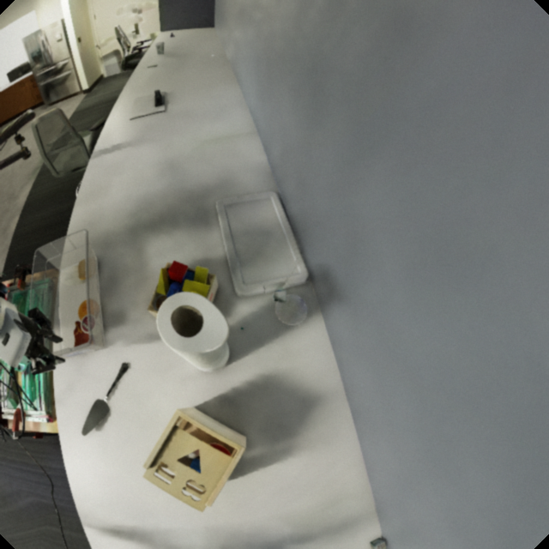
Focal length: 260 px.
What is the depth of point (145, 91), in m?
1.184
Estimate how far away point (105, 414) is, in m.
0.469
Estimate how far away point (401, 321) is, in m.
0.338
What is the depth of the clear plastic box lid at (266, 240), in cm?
73.6
